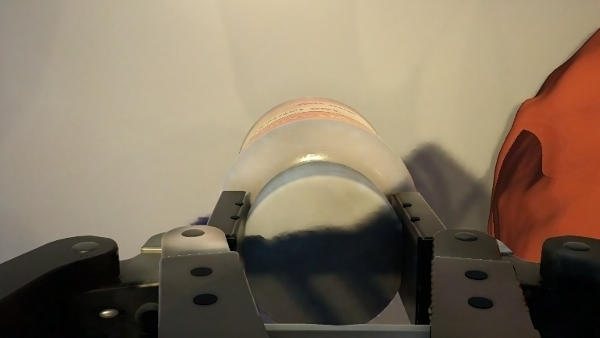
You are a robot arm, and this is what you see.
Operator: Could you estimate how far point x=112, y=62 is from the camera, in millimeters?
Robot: approximately 272 millimeters
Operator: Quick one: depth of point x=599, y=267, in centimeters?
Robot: approximately 9.7 centimeters
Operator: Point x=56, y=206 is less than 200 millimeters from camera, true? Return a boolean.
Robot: false
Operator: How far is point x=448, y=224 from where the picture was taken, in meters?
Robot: approximately 0.296 meters
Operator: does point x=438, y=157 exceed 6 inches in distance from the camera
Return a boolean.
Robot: true
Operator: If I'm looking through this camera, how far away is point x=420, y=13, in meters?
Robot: approximately 0.271 meters
